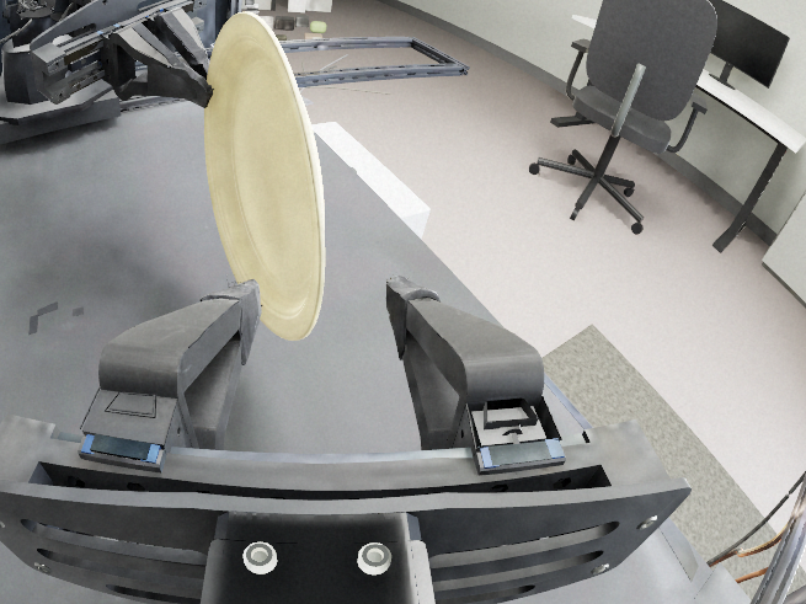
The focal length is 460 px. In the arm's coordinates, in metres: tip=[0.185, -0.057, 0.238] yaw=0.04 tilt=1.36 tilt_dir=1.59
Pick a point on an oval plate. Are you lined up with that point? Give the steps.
Oval plate: at (261, 197)
Spot straight below the gripper: (299, 454)
Offset right in the image ≈ -0.033 m
Offset up in the image ≈ 0.104 m
Image right, in the arm's axes = (cos(yaw), sin(yaw)) = (cos(0.04), sin(0.04)) = (0.999, 0.040)
Image up, in the arm's axes = (-sin(yaw), cos(yaw)) = (-0.040, 0.999)
Move = offset right · image right + offset up · image up = -0.033 · (0.999, 0.040) + 0.104 · (-0.040, 0.999) = (-0.037, 0.103) m
New position = tip + move = (0.185, -0.057) + (-0.037, 0.103) = (0.148, 0.046) m
Length of the move = √((-0.037)² + 0.103²) = 0.109 m
Lined up (within 0.02 m)? 0.109 ≥ 0.02, so no
